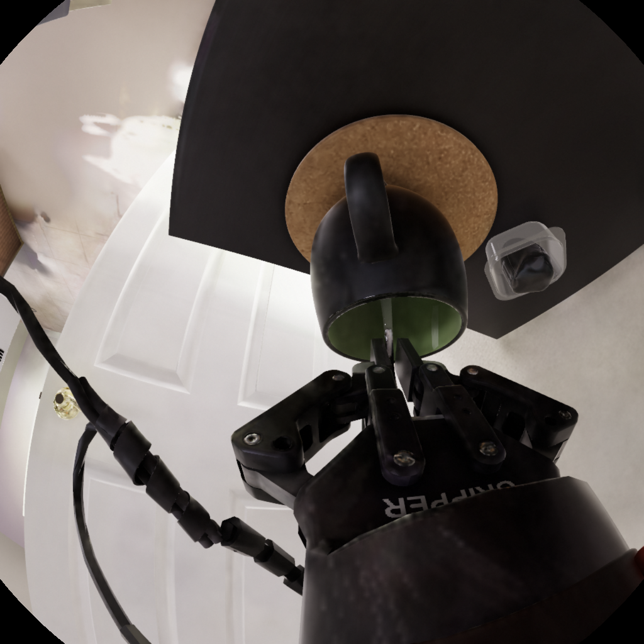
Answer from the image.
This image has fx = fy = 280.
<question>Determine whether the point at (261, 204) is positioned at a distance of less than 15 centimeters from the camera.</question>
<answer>no</answer>
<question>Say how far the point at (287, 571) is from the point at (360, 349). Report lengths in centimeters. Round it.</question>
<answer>~15 centimeters</answer>
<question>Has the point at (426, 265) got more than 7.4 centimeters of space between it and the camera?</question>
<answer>yes</answer>
